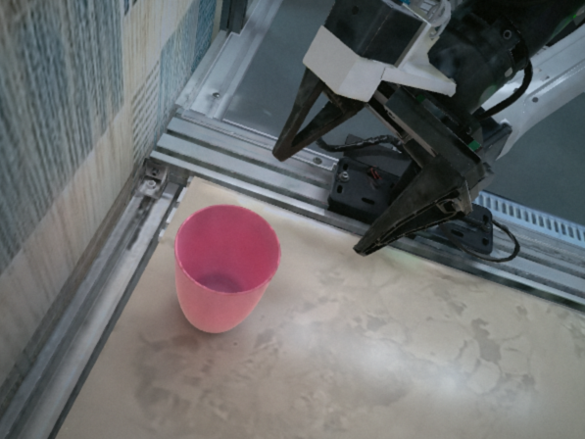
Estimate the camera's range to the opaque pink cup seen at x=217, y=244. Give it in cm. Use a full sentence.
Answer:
The estimated depth of the opaque pink cup seen at x=217, y=244 from the camera is 41 cm.
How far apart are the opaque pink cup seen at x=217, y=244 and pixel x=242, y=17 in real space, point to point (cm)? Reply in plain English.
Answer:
Straight-line distance, the opaque pink cup seen at x=217, y=244 to pixel x=242, y=17: 40 cm.
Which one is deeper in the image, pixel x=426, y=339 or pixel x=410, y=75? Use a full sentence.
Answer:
Checking pixel x=410, y=75 against pixel x=426, y=339, the farther from the camera turns out to be pixel x=426, y=339.
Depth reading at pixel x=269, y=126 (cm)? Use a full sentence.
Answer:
Measured from the camera, pixel x=269, y=126 is 58 cm away.
